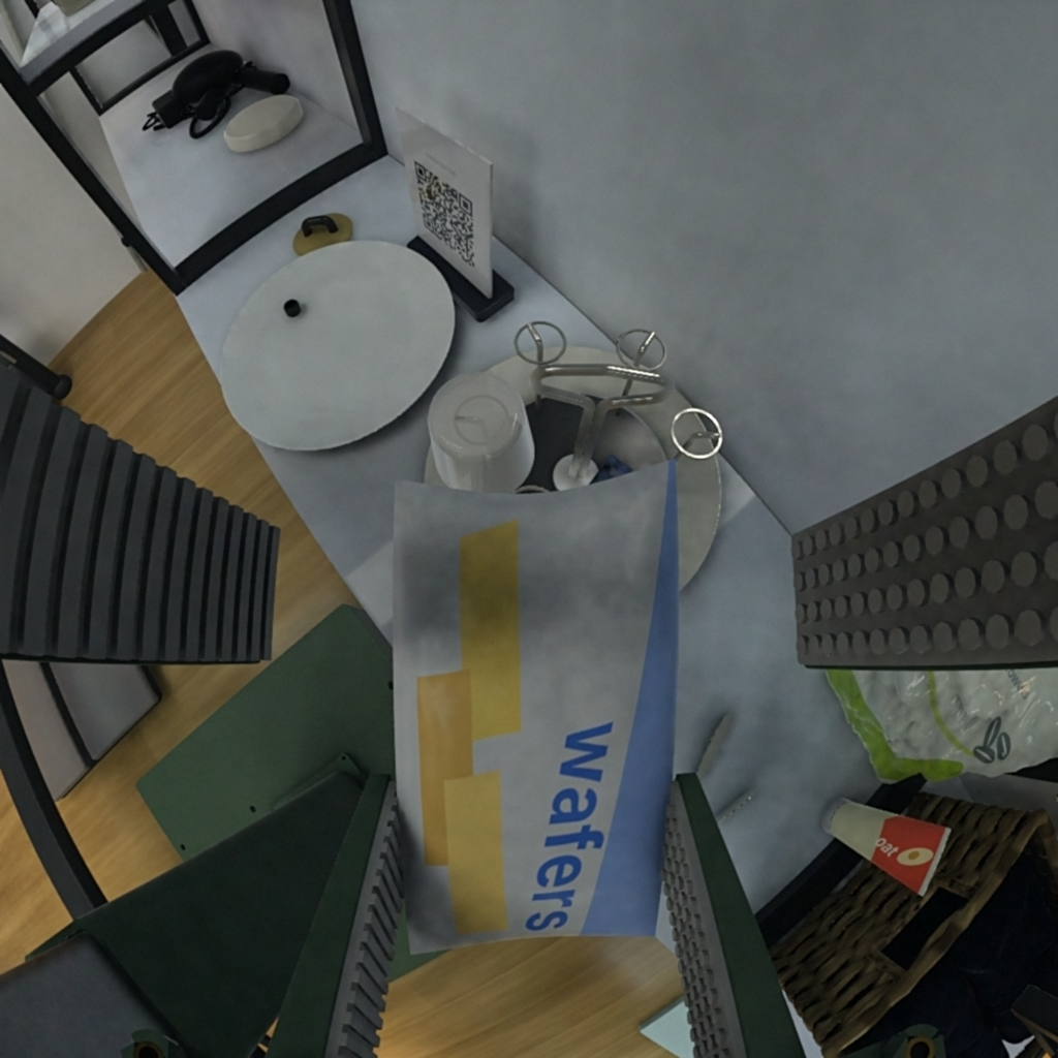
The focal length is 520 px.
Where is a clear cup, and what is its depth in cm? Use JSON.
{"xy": [471, 434], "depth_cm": 34.1}
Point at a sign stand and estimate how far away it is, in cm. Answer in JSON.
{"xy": [452, 219], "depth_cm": 46.0}
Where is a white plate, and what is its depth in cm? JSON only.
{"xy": [302, 384], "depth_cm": 51.4}
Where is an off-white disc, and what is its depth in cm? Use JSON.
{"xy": [259, 117], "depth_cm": 60.6}
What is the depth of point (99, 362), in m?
1.218
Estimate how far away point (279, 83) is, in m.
0.638
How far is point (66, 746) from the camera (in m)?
0.889
